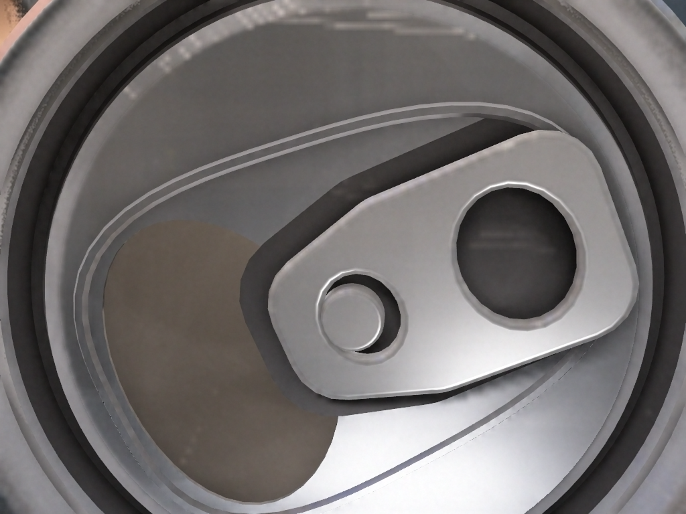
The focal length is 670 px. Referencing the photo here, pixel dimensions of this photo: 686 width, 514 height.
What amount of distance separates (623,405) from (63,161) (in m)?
0.041

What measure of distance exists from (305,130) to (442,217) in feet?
0.034

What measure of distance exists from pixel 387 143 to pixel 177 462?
3.6cm

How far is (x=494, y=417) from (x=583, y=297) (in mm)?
11

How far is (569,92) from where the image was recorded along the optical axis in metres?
0.042

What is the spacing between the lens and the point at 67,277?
1.71 inches

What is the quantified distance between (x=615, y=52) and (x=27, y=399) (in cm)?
4.4

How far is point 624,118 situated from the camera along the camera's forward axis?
0.044 m

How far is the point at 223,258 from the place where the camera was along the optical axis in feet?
0.400

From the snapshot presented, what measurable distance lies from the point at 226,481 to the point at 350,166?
0.035 m

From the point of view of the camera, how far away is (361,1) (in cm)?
4.1

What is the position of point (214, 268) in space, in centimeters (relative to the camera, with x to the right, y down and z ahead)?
(-2.2, 0.2, 11.2)

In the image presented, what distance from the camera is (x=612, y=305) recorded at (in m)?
0.040

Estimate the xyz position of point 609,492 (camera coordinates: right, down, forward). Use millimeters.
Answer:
(19, 17, 47)

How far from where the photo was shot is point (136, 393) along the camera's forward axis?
0.207 feet

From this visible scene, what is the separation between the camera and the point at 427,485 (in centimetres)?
4.6

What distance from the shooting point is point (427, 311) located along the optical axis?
0.135 ft

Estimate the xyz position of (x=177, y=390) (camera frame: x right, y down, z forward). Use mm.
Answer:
(-18, 14, 71)
